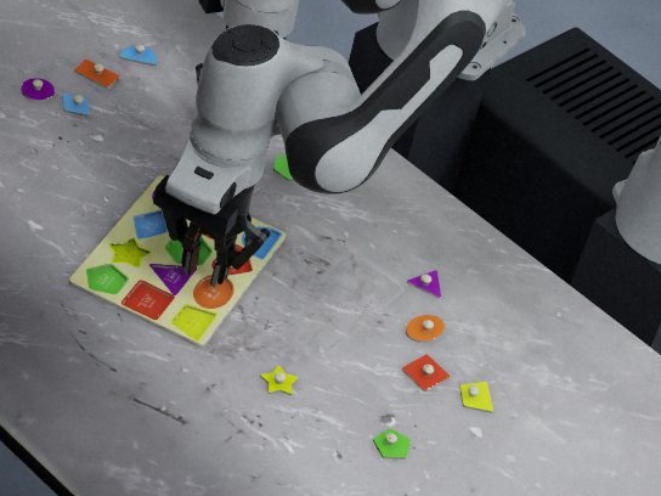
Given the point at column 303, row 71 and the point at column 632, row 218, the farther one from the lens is the point at column 632, row 218.
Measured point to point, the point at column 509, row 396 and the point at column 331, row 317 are 23cm apart.
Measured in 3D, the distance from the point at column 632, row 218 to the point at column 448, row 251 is 25cm.
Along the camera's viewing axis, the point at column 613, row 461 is 233cm out.
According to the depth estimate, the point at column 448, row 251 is 252cm from the camera.
